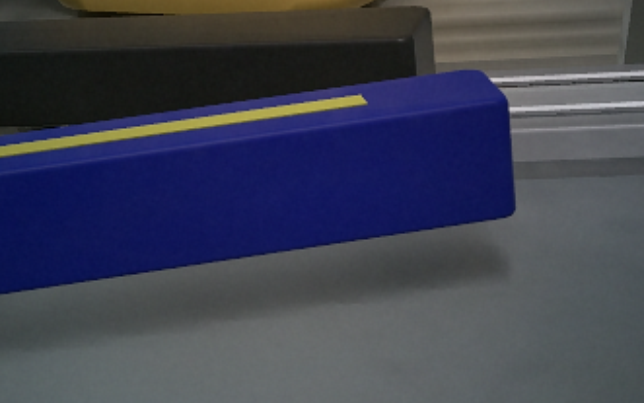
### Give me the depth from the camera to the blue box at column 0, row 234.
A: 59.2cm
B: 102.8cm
A

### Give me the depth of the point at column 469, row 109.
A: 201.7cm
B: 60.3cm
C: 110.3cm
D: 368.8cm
B

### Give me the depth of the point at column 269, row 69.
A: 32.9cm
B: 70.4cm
B

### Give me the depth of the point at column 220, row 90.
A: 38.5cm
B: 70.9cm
B

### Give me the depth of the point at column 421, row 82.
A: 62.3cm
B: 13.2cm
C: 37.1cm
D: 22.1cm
A

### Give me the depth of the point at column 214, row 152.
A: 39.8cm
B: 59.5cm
B

